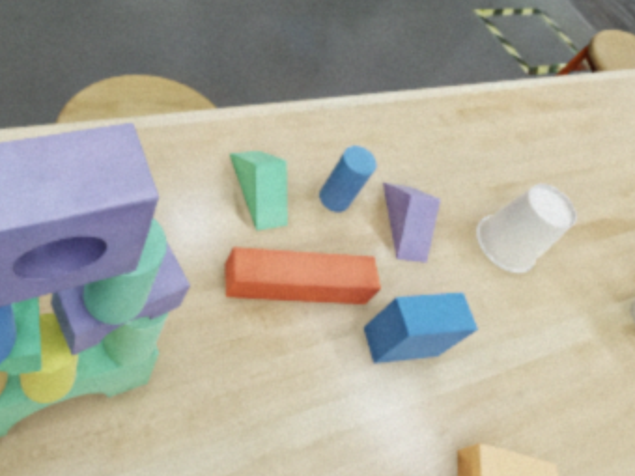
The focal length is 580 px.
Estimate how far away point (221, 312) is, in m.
0.564
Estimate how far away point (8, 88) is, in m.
1.857
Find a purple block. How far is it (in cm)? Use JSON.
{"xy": [0, 228], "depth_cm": 20.1}
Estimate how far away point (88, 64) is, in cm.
201.2
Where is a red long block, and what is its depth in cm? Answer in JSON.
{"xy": [320, 282], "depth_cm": 56.8}
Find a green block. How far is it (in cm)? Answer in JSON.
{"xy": [264, 178], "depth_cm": 62.3}
